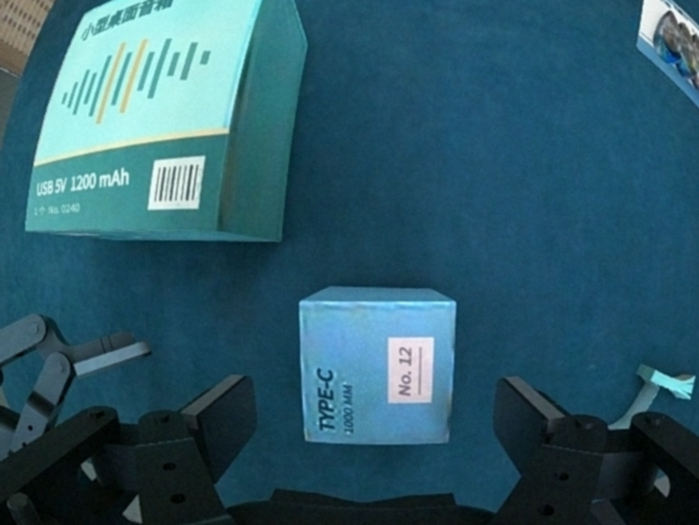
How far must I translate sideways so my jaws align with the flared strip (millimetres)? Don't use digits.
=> Two hundred eighty-eight millimetres to the right.
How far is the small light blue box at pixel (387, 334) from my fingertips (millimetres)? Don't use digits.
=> Thirty-six millimetres.
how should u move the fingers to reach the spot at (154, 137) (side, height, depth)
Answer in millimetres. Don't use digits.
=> One hundred five millimetres to the left, one hundred nine millimetres up, twelve millimetres forward.
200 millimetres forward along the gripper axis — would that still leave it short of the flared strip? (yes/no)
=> No.
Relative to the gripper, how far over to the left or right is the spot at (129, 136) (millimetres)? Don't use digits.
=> One hundred twenty-three millimetres to the left.
